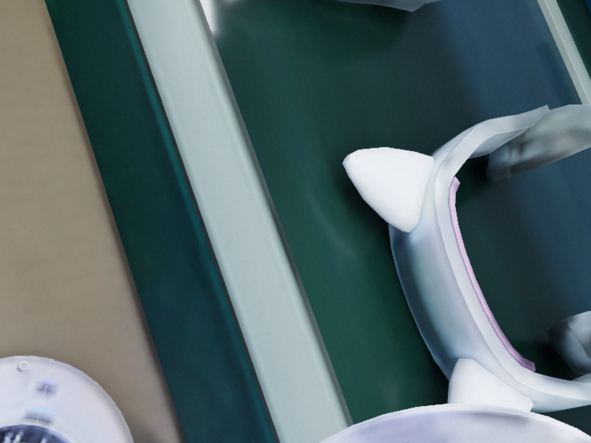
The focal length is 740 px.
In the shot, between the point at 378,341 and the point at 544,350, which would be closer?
the point at 378,341

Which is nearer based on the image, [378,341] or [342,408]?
[342,408]

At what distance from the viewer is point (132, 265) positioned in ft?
1.01

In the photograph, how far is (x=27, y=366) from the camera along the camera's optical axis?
258 mm

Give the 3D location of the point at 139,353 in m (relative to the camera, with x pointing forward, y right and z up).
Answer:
(0.291, -0.061, -0.052)

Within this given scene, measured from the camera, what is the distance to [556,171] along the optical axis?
1.844 feet

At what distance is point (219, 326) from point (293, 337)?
0.04 m

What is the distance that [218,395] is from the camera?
30.9 cm

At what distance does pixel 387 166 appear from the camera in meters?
0.39

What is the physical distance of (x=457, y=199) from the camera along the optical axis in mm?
469

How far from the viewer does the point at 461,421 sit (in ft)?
0.51

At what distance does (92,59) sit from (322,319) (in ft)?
0.53

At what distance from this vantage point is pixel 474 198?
1.576 feet

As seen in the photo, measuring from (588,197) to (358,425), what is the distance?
18.90 inches

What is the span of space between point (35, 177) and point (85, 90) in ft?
0.17

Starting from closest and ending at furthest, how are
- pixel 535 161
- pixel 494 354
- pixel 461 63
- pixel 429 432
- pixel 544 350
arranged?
pixel 429 432
pixel 494 354
pixel 535 161
pixel 544 350
pixel 461 63

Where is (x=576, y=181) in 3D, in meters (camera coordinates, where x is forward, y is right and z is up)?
(0.577, 0.224, 0.032)

